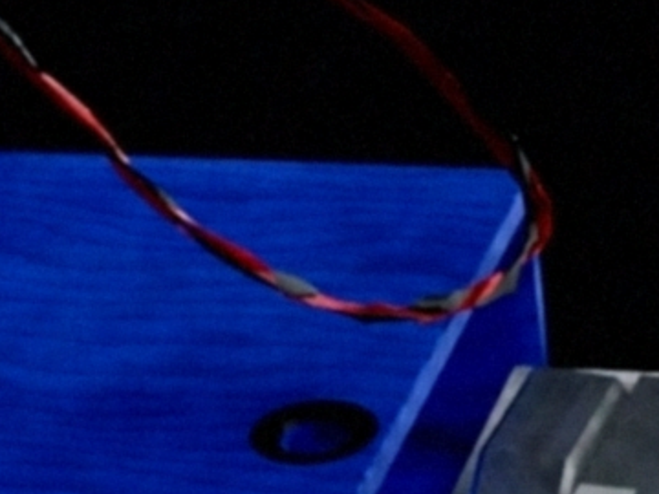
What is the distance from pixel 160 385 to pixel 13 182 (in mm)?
68

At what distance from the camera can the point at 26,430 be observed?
20.16 inches

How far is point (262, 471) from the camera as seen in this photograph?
0.497 meters

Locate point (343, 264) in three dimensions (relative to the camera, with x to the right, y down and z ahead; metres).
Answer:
(0.002, 0.002, 0.544)

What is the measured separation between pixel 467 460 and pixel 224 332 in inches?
2.47

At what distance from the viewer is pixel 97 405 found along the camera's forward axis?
0.516 m

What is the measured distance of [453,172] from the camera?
56.5 cm

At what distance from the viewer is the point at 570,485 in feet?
1.686

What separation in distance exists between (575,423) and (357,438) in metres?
0.034

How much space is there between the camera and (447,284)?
21.10 inches

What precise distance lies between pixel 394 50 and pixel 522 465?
13.3 cm

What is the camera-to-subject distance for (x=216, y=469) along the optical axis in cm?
49.9

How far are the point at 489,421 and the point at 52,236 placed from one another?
6.5 cm

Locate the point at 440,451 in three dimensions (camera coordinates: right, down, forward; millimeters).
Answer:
(16, 29, 583)

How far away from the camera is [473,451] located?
1.820ft

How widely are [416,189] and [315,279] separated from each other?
0.091ft

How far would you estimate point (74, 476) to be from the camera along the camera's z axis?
0.501m

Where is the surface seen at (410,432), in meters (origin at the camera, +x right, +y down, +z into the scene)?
(0.012, 0.027, 0.586)
